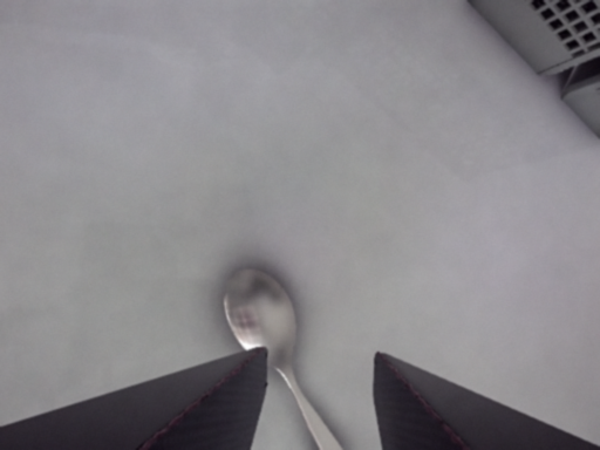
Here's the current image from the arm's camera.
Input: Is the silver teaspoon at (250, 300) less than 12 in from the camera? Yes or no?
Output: Yes.
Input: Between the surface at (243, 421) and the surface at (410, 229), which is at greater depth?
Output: surface at (410, 229)
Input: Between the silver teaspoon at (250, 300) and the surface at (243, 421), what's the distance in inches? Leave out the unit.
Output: 3.4
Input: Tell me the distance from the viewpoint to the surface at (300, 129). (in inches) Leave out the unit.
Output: 7.8
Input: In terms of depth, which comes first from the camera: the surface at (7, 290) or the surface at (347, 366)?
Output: surface at (7, 290)
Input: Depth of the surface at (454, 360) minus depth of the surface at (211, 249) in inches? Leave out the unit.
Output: 1.5
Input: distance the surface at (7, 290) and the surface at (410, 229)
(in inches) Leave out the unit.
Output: 6.5
